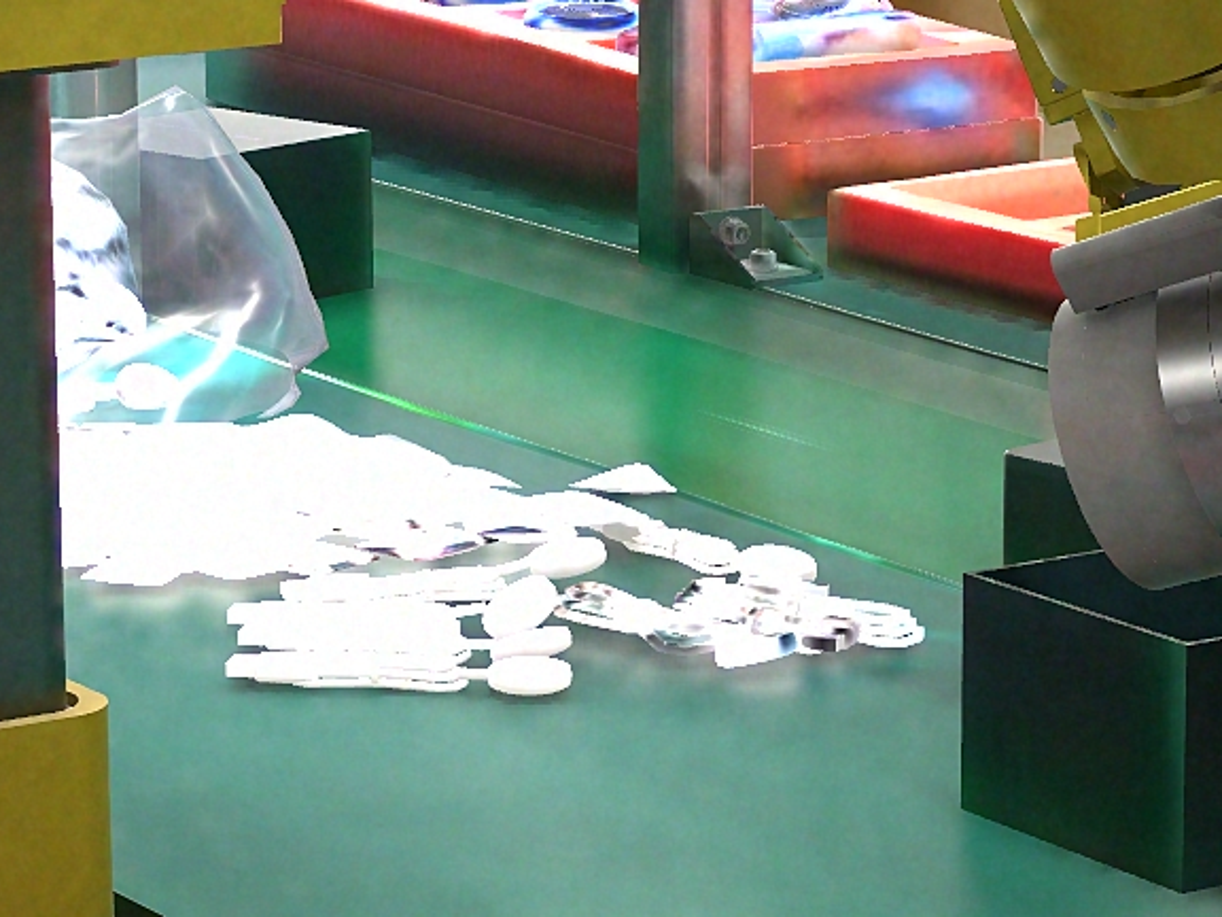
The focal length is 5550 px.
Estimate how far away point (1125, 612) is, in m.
1.705
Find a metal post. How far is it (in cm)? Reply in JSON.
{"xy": [709, 54], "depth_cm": 262.1}
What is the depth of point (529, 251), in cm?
269.5
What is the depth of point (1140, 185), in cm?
170.2
